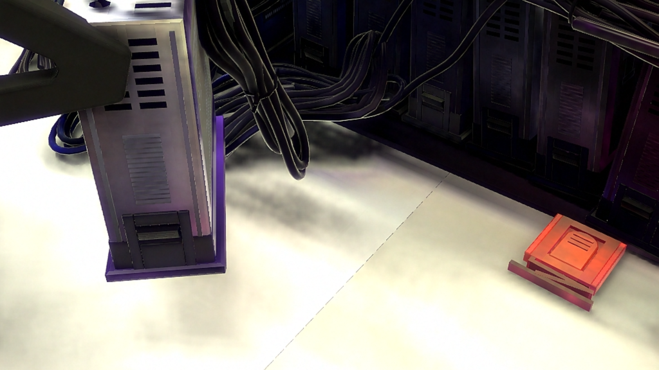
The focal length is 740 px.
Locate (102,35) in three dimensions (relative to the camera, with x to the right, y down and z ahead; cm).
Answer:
(-4.9, -3.2, 16.1)

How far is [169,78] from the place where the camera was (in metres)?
0.171

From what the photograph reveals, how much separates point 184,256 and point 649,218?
0.563ft

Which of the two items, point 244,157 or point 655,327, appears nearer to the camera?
point 655,327

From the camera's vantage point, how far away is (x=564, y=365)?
248 mm

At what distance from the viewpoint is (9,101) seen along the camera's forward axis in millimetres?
163

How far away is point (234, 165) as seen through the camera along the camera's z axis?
0.329 meters

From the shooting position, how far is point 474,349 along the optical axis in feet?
0.830

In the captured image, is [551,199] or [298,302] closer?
[298,302]

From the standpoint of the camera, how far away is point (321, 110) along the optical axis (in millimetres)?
305

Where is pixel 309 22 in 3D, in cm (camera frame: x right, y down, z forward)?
(-1.0, -7.7, 35.0)

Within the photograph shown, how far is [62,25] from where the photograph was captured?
0.155 meters

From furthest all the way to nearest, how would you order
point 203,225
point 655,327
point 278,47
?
point 278,47, point 655,327, point 203,225

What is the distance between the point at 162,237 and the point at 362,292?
0.095m

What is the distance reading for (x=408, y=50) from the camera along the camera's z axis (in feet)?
1.086

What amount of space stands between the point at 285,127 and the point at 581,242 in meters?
0.123
